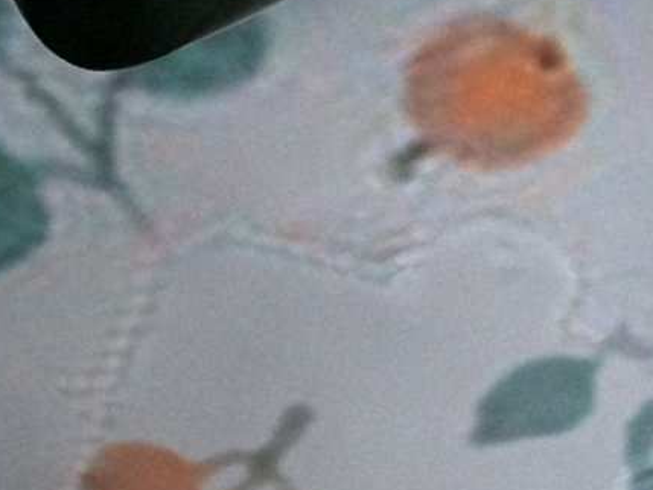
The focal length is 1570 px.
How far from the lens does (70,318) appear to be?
0.24 m

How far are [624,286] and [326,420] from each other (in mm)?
54

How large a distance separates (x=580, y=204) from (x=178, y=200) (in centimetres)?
5.7

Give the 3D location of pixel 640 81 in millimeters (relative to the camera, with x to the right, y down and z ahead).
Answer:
(42, -22, 208)

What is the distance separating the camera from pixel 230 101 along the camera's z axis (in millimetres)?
214

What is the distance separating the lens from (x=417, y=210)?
22.5 cm

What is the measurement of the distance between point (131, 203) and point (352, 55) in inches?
1.62

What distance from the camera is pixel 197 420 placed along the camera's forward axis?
25.5 cm

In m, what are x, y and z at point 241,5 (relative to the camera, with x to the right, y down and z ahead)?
(-0.009, -0.025, 0.167)

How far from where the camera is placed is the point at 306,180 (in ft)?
0.73

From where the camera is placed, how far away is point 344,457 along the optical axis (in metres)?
0.26

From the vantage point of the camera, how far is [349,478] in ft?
0.86

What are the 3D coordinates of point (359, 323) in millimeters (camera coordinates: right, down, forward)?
(5, 12, 240)

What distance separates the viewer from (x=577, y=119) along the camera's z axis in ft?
0.70

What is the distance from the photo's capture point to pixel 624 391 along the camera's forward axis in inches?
9.69
